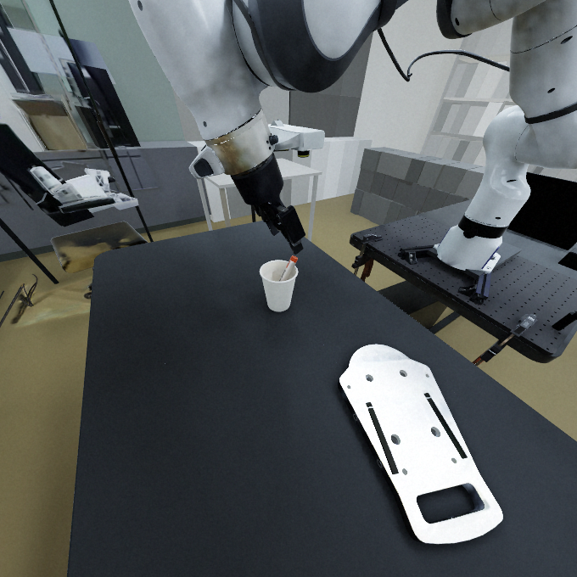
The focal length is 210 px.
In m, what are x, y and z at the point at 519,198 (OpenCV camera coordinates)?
(0.584, -0.224, 0.518)

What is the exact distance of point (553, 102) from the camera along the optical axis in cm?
39.9

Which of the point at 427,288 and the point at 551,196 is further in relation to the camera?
the point at 551,196

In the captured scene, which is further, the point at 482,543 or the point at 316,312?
the point at 316,312

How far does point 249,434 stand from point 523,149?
2.718 ft

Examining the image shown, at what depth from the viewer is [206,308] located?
545 millimetres

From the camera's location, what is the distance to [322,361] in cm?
43.4

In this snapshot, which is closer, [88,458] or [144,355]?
[88,458]

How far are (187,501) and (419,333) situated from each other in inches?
21.06

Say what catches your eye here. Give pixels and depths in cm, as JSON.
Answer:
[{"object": "white cup", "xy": [282, 293], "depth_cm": 49.0}, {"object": "metal plate", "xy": [442, 454], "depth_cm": 29.5}]

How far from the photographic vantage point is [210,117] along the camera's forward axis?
25.9 cm

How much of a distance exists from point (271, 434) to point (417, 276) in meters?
0.628

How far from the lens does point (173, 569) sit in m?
0.229

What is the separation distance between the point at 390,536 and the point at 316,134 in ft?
1.765

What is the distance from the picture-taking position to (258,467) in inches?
11.77

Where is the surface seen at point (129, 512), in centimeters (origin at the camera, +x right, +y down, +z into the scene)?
(-20.2, 29.0, 26.4)

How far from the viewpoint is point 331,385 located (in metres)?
0.394

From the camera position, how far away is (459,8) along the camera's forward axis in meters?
0.354
